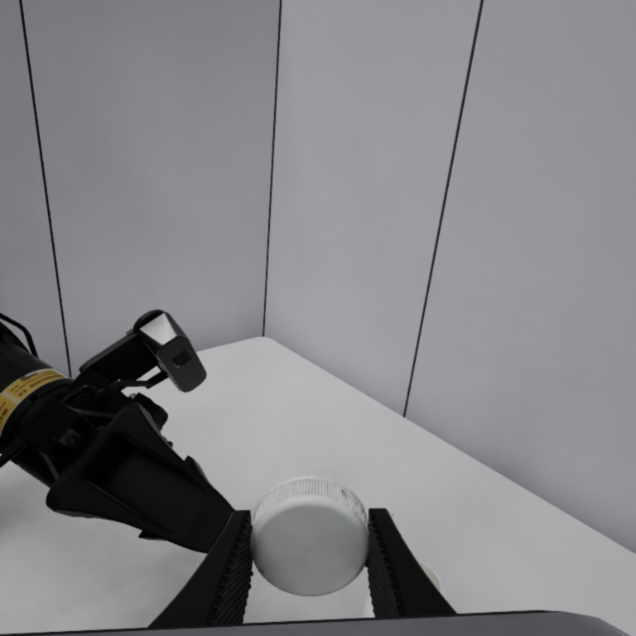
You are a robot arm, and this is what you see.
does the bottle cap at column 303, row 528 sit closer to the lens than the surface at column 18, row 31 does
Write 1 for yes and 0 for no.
1
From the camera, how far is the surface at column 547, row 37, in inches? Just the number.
17.7
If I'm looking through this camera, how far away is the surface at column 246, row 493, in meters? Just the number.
0.502
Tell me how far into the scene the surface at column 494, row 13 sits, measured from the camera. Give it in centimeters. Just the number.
48.6
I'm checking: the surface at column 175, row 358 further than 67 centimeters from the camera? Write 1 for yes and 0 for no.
0
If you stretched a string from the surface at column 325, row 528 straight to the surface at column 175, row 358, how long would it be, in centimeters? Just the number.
22.3
